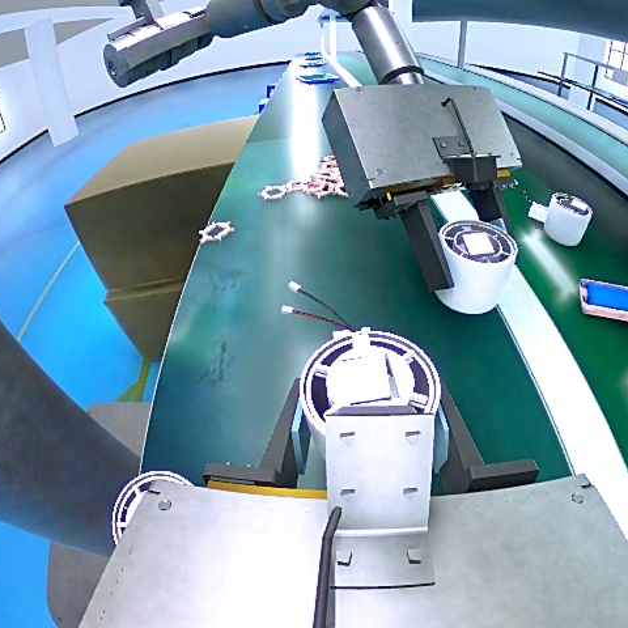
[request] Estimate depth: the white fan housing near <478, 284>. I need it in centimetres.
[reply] 23.6 cm.
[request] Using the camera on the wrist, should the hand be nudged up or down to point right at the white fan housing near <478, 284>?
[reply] Up.
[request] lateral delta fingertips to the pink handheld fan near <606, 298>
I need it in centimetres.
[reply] 26.9 cm right.
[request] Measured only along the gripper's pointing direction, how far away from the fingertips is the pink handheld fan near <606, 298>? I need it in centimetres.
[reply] 14.9 cm.
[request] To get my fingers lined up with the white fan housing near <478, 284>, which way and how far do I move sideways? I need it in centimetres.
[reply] 8.1 cm right.
